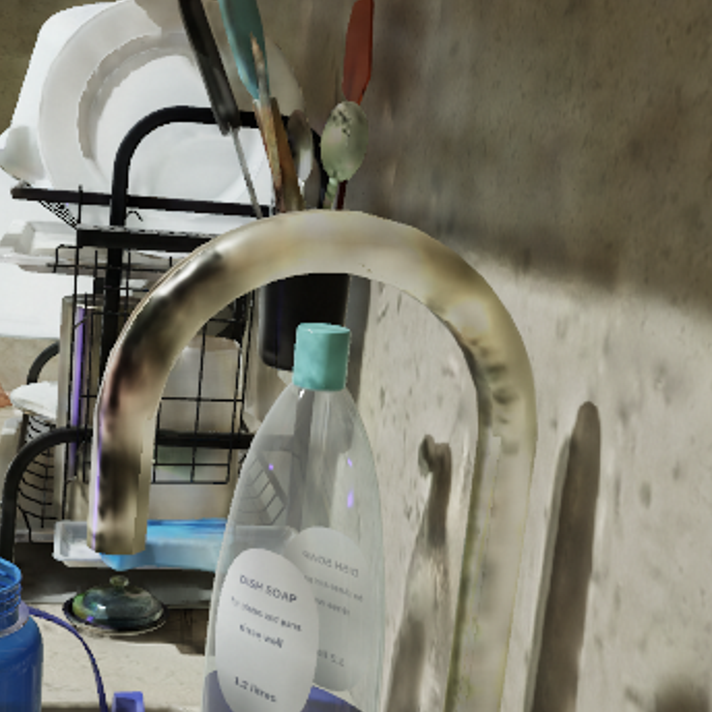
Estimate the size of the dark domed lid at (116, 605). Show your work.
True size ~ 8.2 cm
Edge pixels: (62, 605), (165, 605)
Size in the image = 165 - 62 = 103 px
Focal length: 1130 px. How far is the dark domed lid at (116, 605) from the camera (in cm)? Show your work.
Distance from the camera = focal length * true size / size in the image = 1130 * 8.2 / 103 = 90.0 cm
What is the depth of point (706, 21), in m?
0.408
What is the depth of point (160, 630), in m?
0.891
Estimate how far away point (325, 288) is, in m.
0.824
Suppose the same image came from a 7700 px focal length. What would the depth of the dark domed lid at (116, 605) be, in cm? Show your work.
Distance from the camera = focal length * true size / size in the image = 7700 * 8.2 / 103 = 613.0 cm
